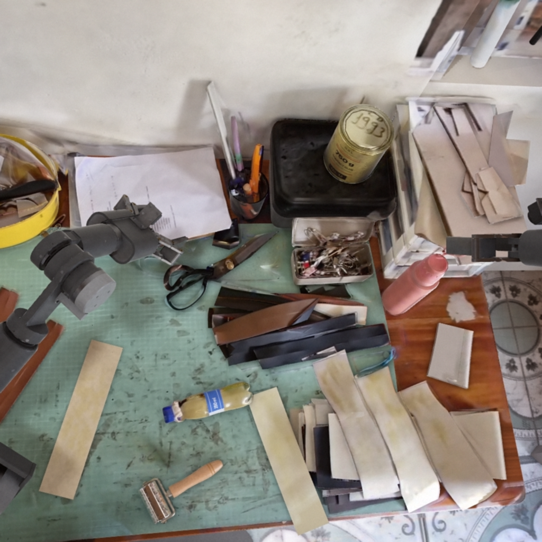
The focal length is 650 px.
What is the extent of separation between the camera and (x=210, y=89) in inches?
48.64

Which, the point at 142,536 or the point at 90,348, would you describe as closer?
the point at 142,536

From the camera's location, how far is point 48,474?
1211 mm

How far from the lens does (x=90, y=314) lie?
132.6cm

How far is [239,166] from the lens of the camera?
1.369 metres

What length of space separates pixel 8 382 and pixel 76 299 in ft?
0.520

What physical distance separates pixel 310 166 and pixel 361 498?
2.211 ft

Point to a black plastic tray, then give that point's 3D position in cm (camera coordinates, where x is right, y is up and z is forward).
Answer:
(371, 197), at (20.9, 15.3, 134.2)

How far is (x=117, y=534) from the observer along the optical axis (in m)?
1.197

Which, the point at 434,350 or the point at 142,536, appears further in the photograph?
the point at 434,350

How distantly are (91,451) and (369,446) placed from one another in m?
0.542

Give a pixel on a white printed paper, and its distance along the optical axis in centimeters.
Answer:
(181, 187), 140.6 centimeters

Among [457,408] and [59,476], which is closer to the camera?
[59,476]

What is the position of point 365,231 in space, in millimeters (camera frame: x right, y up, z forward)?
(206, 86, 1415)

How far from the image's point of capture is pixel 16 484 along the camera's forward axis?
35.21 inches

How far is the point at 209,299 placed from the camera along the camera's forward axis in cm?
137.7

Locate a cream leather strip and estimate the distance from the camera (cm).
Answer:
[72,429], 124.4 cm

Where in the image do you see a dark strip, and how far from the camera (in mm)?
[276, 351], 1347 mm

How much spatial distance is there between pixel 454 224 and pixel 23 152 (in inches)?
33.48

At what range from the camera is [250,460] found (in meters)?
1.279

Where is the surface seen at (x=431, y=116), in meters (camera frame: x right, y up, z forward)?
(0.330, 0.319, 1.337)
